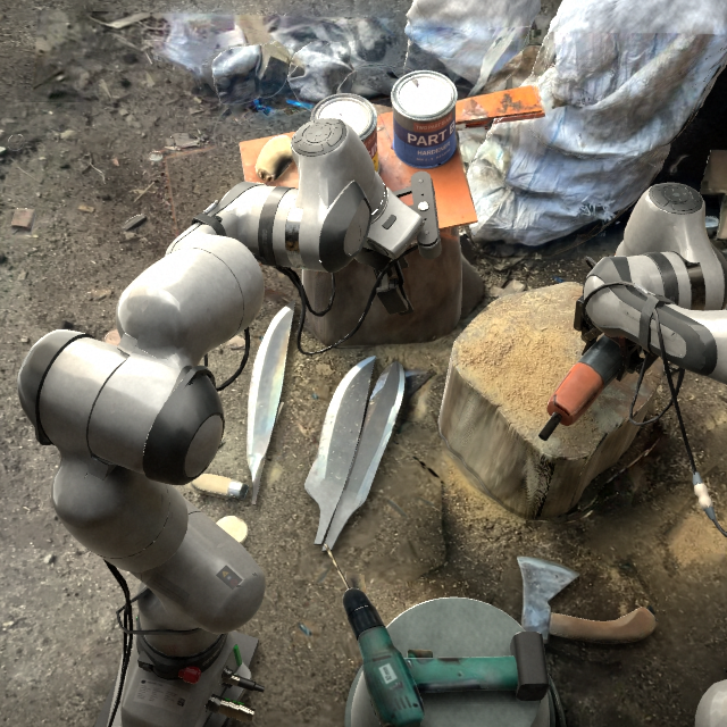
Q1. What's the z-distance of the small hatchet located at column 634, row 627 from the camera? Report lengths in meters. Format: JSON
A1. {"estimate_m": 1.99}

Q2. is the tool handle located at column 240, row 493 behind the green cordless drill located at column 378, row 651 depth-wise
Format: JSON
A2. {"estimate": true}

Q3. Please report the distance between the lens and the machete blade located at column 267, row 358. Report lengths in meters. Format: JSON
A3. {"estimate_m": 2.27}

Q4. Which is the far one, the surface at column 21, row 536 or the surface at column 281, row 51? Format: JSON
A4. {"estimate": "surface at column 281, row 51"}

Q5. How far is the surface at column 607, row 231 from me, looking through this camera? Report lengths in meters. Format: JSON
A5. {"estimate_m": 2.47}

